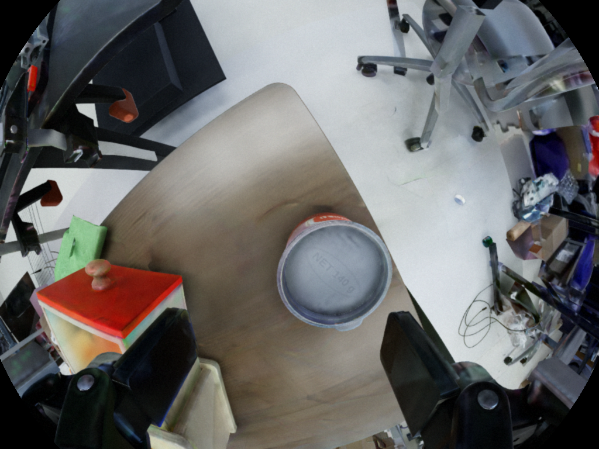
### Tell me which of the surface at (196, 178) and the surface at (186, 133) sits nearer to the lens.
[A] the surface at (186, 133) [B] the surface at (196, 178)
[B] the surface at (196, 178)

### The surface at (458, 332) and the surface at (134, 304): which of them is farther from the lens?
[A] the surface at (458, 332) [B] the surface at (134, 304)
[A] the surface at (458, 332)

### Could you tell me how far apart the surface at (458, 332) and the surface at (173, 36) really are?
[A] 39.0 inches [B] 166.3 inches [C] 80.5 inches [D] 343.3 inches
[C] 80.5 inches

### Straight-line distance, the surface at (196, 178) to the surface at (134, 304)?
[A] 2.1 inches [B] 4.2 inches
[B] 4.2 inches

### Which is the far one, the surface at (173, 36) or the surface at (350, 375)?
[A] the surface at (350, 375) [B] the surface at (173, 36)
[B] the surface at (173, 36)

